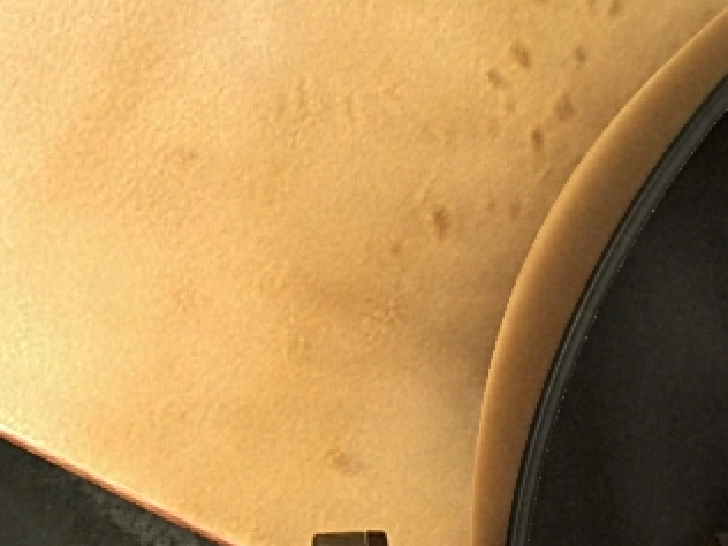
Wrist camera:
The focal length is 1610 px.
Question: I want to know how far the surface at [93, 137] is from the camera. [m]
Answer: around 0.218 m

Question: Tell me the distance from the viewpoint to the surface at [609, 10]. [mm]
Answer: around 234 mm

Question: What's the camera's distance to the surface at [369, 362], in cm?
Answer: around 23.6 cm

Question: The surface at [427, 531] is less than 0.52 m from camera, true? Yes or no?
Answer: yes

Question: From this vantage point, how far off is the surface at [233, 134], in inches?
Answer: around 8.8 in

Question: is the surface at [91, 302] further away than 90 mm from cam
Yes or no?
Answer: yes

